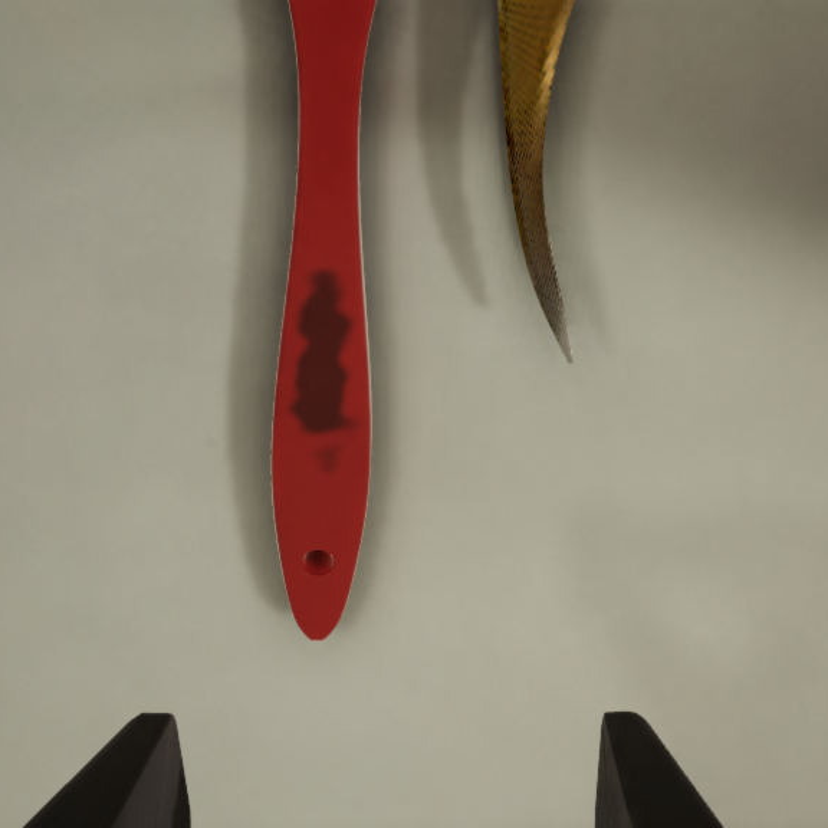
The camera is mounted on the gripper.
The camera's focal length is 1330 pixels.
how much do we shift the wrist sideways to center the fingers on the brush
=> 1.0 centimeters left.
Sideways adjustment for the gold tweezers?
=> 1.4 centimeters right.
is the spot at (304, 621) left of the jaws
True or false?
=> True.
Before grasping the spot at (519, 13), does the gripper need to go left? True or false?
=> False.
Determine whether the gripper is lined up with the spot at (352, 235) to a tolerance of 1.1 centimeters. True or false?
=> False.
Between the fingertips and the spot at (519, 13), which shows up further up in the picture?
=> The spot at (519, 13).
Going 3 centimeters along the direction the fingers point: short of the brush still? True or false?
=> True.
